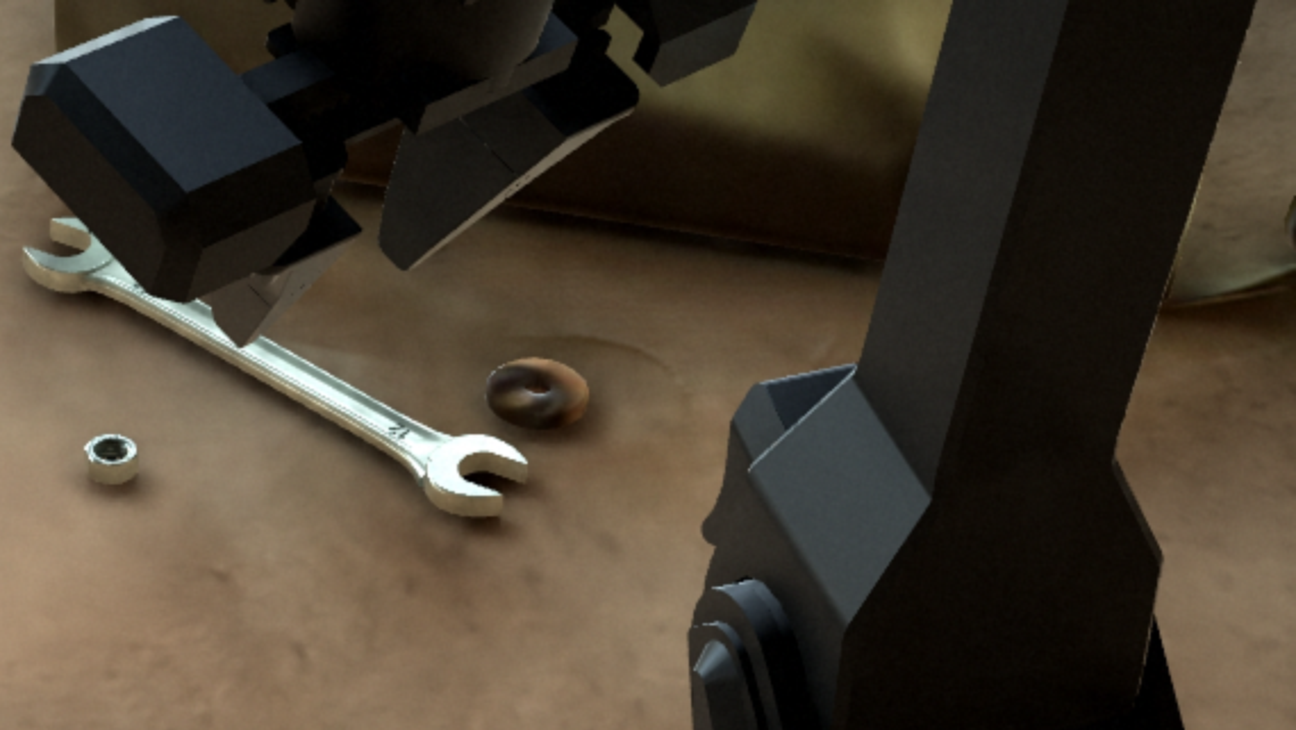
Quick check: width of the brown washer?
=> 26 millimeters
